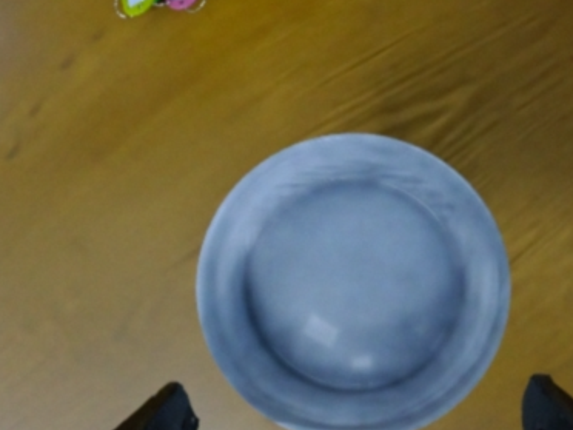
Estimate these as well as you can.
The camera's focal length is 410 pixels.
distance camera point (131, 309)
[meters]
approximately 0.211m
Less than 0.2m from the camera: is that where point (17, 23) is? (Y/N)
N
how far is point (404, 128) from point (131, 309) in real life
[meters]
approximately 0.173m
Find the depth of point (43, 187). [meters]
approximately 0.225m
